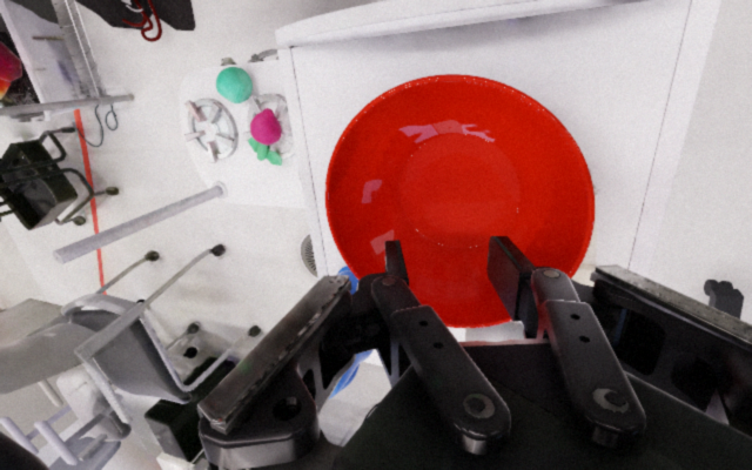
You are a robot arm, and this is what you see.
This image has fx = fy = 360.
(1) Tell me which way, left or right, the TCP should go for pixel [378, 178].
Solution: left
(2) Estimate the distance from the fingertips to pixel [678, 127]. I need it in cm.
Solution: 15.2 cm
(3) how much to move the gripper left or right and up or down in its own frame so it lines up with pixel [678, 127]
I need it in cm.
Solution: 13.4 cm to the right, 5.1 cm up
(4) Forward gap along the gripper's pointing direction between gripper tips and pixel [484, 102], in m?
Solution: 0.064 m
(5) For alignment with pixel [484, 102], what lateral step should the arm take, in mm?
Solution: 31 mm to the right
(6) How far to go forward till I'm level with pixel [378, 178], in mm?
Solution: 106 mm
